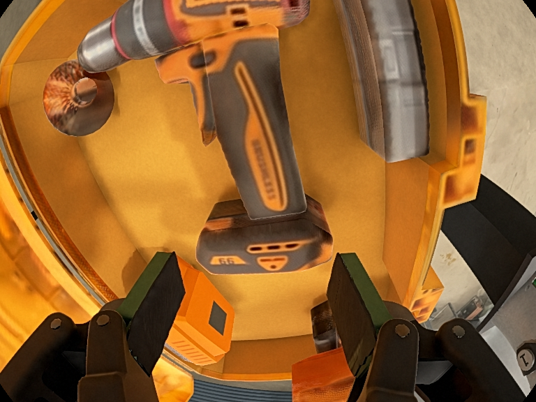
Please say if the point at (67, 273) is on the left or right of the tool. That's left.
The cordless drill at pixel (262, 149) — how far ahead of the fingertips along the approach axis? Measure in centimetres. 4 centimetres along the approach axis.
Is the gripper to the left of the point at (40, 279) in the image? No
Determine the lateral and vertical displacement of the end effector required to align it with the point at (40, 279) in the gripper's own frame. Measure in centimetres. Go 24 centimetres to the left and 6 centimetres down.
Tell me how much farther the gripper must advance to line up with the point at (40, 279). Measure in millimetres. About 19 millimetres along the axis.
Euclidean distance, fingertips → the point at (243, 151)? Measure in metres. roughly 0.06 metres
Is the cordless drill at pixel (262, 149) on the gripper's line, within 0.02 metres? No
